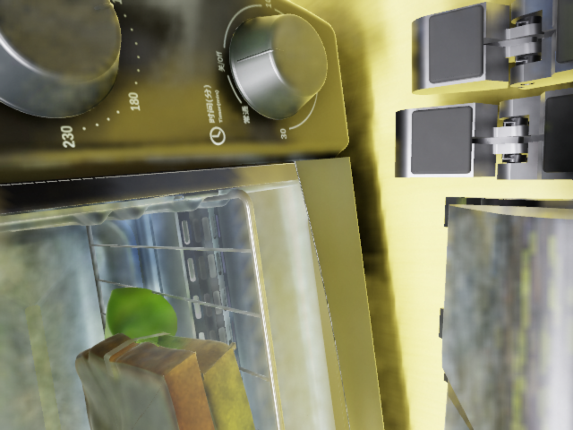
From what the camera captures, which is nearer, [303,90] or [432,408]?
[303,90]

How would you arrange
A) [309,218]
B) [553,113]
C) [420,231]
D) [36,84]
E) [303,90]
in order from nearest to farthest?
1. [36,84]
2. [553,113]
3. [303,90]
4. [309,218]
5. [420,231]

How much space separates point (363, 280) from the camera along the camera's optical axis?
18.7cm

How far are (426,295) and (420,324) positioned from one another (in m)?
0.02

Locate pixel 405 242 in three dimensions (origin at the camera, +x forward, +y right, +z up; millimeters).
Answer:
(200, 57, -13)

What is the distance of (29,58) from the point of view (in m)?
0.09

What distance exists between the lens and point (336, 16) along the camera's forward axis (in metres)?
0.21

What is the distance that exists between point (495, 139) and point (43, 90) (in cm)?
12.7

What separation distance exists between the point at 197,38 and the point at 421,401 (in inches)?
7.54

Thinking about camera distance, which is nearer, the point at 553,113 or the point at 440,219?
the point at 553,113

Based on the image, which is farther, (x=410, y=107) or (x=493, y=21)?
(x=410, y=107)

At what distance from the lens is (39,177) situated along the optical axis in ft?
0.36

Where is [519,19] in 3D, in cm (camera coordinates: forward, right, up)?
(12.8, 7.1, 6.0)

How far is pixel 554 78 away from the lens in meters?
0.12

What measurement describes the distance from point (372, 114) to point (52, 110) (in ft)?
0.47

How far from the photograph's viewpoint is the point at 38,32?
0.288 feet

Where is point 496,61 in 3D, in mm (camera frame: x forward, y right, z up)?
(127, 64, 47)

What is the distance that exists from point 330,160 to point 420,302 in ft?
0.27

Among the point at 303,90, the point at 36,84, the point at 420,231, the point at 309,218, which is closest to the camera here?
the point at 36,84

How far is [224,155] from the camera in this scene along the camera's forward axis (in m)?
0.14

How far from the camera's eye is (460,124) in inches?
5.05

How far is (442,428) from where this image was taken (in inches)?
7.91

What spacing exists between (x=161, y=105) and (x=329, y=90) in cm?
7.6
